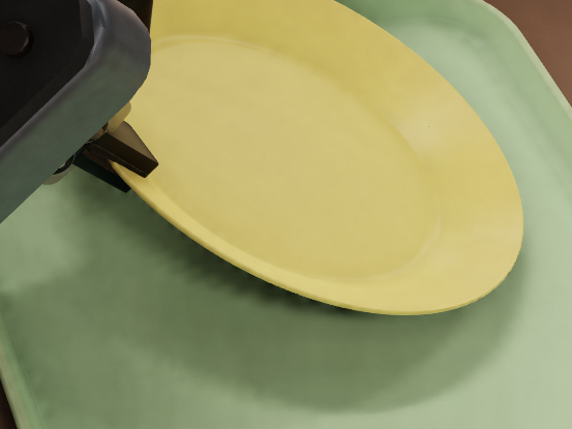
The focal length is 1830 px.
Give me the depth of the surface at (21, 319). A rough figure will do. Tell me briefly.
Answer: The depth at the surface at (21, 319) is 60 centimeters.
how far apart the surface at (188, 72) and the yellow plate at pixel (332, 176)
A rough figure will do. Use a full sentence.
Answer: A straight line from the surface at (188, 72) to the yellow plate at pixel (332, 176) would be 7 centimeters long.
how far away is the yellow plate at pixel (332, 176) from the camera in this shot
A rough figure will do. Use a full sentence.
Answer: The depth of the yellow plate at pixel (332, 176) is 67 centimeters.
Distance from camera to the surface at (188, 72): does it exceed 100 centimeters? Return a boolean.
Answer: False
